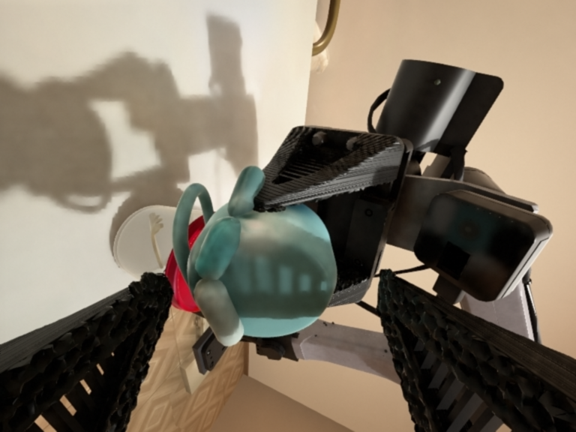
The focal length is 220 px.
Order pixel (x=435, y=223) and pixel (x=270, y=292) by distance to the camera: which is closest? Answer: pixel (x=270, y=292)
Looking at this photo, what's the depth of pixel (x=13, y=326)? [inches] Roughly is fine. Digits only. Answer: 6
Can you measure pixel (x=172, y=283) to pixel (x=282, y=278)? [inches] Roughly is fine. Digits only. Answer: 5
Depth check: which is nearer the camera, pixel (x=282, y=278) or pixel (x=286, y=118)? Answer: pixel (x=282, y=278)
Judging by depth only, is pixel (x=172, y=283) nearer to the viewer than pixel (x=135, y=285)? Reply YES or NO. Answer: NO
